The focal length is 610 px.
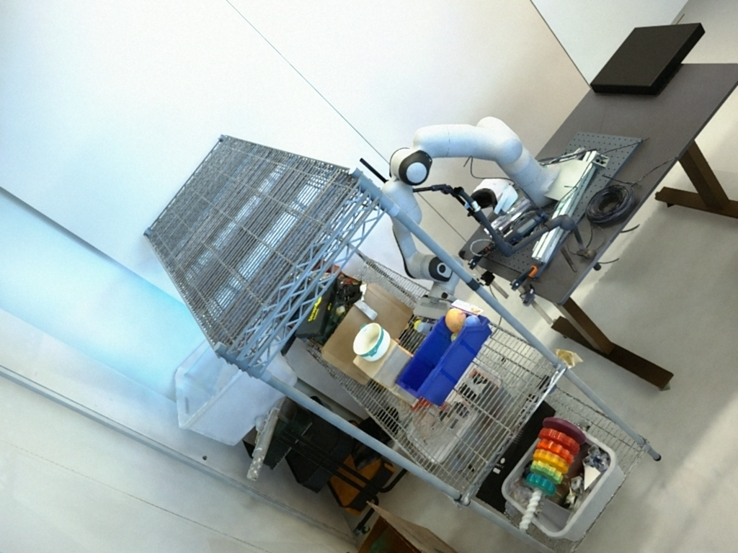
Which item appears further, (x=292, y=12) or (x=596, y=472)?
(x=292, y=12)

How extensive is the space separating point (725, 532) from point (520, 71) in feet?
7.537

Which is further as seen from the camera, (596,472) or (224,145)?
(224,145)

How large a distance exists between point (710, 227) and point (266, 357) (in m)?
1.964

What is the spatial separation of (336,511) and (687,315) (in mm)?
1902

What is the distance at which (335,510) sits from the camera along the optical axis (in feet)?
10.225

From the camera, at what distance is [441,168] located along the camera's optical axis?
314.5 centimetres

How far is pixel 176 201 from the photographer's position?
2463 mm

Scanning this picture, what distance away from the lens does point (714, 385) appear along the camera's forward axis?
2.218 m

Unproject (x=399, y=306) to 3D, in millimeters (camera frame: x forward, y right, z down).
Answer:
(2469, 124, 121)

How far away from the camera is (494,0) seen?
3.024 metres

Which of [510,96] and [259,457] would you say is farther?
[510,96]

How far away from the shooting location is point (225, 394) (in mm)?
2503

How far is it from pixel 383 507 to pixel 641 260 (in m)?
1.684

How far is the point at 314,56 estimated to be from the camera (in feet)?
8.869

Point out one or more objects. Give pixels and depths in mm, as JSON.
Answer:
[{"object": "black flat box", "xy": [654, 47], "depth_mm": 2263}, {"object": "blue plastic bin", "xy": [431, 383], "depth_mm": 2016}, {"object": "wooden box", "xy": [388, 374], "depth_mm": 2103}, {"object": "orange rounded toy", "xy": [458, 316], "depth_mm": 2077}]

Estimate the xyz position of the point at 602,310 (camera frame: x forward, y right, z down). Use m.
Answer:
(2.750, 1.050, 0.154)

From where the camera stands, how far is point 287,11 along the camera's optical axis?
260.3cm
